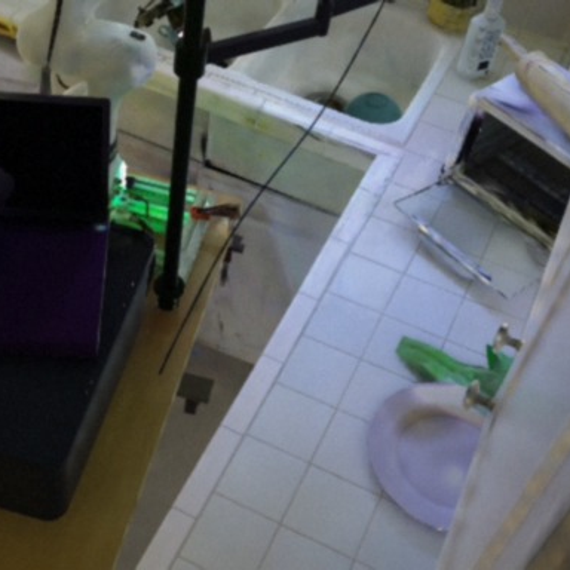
Operator: Measure the width of the white soap dispenser bottle at (481, 60) from the image.
Robot: 8 cm
Operator: longest dimension the white soap dispenser bottle at (481, 60)
Robot: 14 cm
Operator: Which is nearest the camera out of the white soap dispenser bottle at (481, 60) and the rolling pin?
Robot: the rolling pin
Operator: I'm wondering how far the white soap dispenser bottle at (481, 60) is from the rolling pin at (552, 83).
Robot: 43 cm
